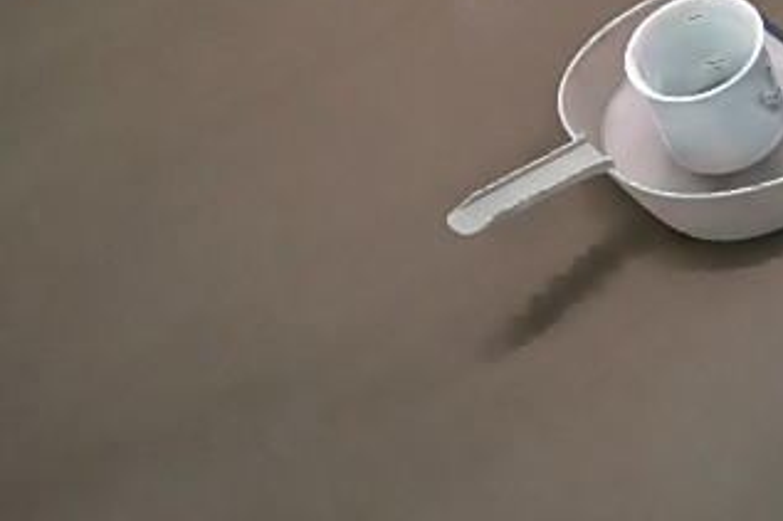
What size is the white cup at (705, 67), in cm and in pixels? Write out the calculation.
Physical span ≈ 12.0 cm
Edge pixels: (670, 2), (755, 160)
Apparent span = √((755 - 670)² + (160 - 2)²) = 179 px
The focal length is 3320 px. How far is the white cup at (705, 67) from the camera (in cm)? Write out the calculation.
Depth = focal length · physical span / apparent span = 3320 · 12.0 / 179 = 222.6 cm
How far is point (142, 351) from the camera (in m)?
2.276
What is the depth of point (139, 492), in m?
2.190
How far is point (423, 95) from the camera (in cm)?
236.1
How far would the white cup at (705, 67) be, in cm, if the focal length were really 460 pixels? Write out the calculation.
Depth = focal length · physical span / apparent span = 460 · 12.0 / 179 = 30.8 cm
